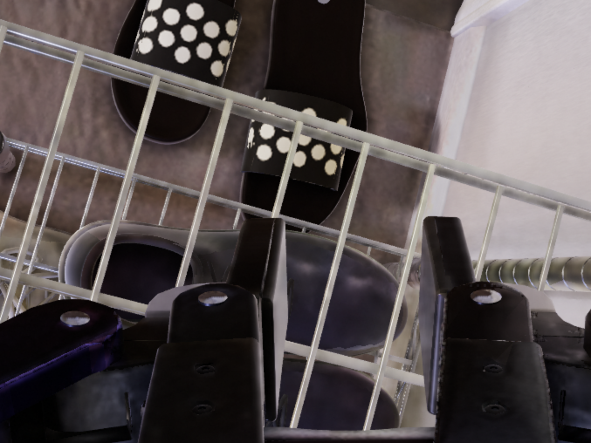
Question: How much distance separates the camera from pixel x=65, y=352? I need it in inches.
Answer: The depth is 4.9 inches.

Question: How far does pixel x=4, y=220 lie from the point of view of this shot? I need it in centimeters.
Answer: That's 79.3 centimeters.

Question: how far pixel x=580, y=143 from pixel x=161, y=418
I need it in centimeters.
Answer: Approximately 64.0 centimeters.

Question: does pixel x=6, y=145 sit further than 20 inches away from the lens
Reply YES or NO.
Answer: YES.

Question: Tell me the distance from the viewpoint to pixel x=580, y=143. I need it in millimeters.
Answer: Around 693 millimeters.

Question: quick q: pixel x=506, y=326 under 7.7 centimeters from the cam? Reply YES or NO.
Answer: NO.

